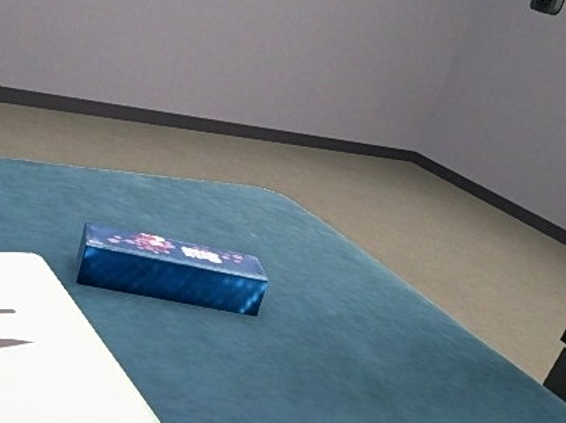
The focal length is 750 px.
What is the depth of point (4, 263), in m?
0.509
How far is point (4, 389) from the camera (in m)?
0.384
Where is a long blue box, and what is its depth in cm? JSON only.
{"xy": [152, 278], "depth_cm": 62.7}
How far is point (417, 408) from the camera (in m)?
0.596
